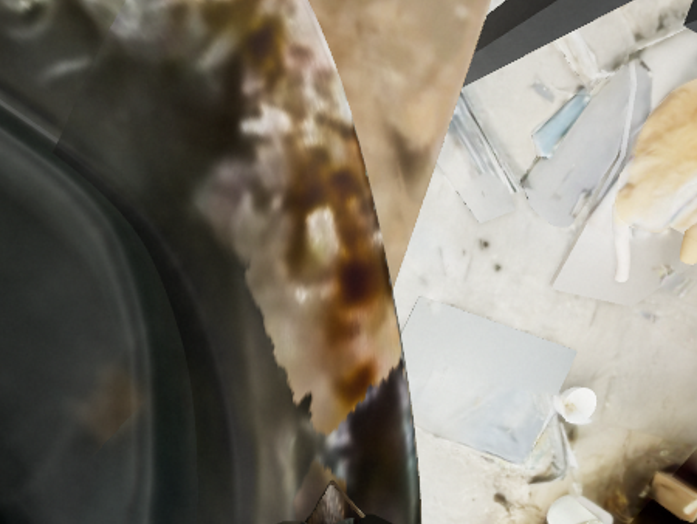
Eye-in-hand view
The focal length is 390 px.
Tell me the distance between the camera and the grey floor mat at (490, 408). In centimetres, please. Format: JSON -> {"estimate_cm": 122.5}
Give the depth of point (72, 513) relative to the camera. In centimetres, please. Format: JSON -> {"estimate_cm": 10.7}
distance from camera to point (631, 267)? In centimetres, please. Format: JSON -> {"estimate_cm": 122.8}
Pick the farther one: point (583, 393) or the light blue scrap at (556, 124). Format: JSON -> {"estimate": "point (583, 393)"}
closer to camera: point (572, 134) or point (305, 504)? Format: JSON -> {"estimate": "point (305, 504)"}
Seen from the camera, which is farther off, point (22, 481) or point (115, 146)? Format: JSON -> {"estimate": "point (22, 481)"}
distance from point (305, 504) to the grey floor mat at (490, 408)? In centimetres, please. Format: JSON -> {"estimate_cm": 131.7}
